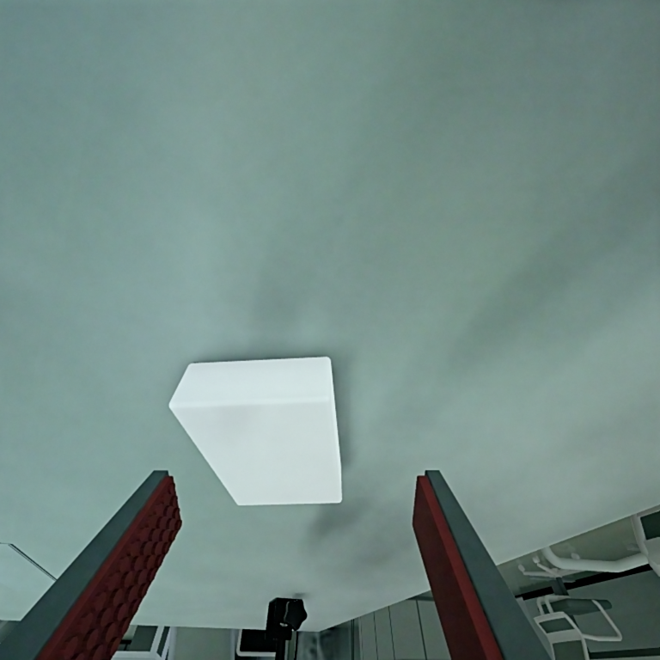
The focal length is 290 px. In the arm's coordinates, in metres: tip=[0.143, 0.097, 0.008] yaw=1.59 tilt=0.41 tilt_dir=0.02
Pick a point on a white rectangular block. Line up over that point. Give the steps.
White rectangular block: at (292, 441)
Spot straight below the gripper: (304, 424)
Error right in the image ≈ -0.006 m
Error up in the image ≈ -0.014 m
Image right, in the arm's axes = (cos(yaw), sin(yaw)) = (cos(1.59), sin(1.59)) = (-0.019, 1.000)
Image up, in the arm's axes = (-sin(yaw), cos(yaw)) = (-1.000, -0.019)
Move = error right · image right + error up · image up = -0.006 · (-0.019, 1.000) + (-0.014) · (-1.000, -0.019) = (0.014, -0.006) m
New position = tip + move = (0.143, 0.097) + (0.014, -0.006) = (0.157, 0.091) m
Distance to move = √(0.014² + (-0.006)²) = 0.015 m
Lined up already (within 0.02 m)? 0.015 < 0.02, so yes
